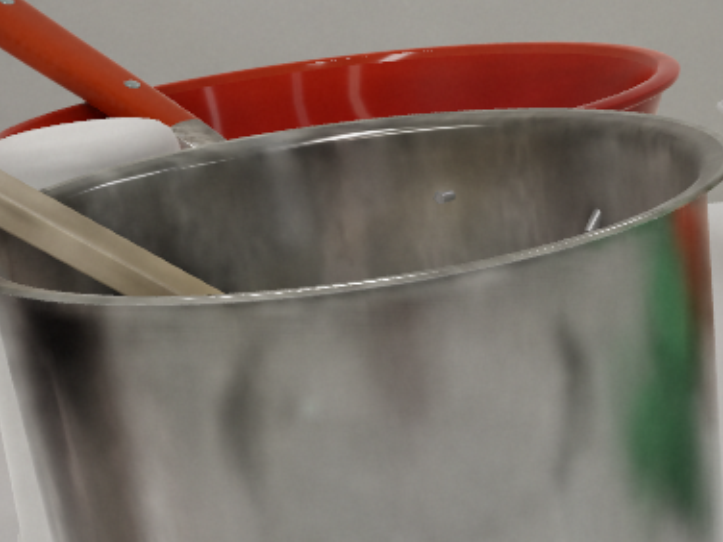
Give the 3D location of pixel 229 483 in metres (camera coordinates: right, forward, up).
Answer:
(-0.013, 0.144, -0.022)

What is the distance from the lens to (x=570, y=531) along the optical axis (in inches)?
5.82

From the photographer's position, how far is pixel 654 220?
0.489 feet

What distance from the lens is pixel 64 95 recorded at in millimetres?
596

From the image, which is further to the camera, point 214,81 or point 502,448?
point 214,81

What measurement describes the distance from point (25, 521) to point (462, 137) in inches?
3.83

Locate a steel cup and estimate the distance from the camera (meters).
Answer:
(429, 371), 0.139 meters

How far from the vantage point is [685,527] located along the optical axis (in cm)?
16.1

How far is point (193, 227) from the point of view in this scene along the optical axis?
21.7cm

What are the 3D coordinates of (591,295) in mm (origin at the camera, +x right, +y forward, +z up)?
(24, 144, -2)

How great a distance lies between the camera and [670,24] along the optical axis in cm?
71.2

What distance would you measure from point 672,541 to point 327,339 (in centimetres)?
5.1

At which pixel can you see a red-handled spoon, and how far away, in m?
(89,68), 0.372 m

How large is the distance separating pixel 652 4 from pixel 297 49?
0.631 ft

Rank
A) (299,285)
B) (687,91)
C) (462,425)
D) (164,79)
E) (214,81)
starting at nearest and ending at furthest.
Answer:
1. (462,425)
2. (299,285)
3. (214,81)
4. (164,79)
5. (687,91)

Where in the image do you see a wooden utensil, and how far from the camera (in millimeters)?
(50,235), 179 millimeters

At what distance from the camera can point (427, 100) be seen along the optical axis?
1.320 feet

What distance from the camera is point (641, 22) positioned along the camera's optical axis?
0.705 metres

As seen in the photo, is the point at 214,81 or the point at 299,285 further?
the point at 214,81
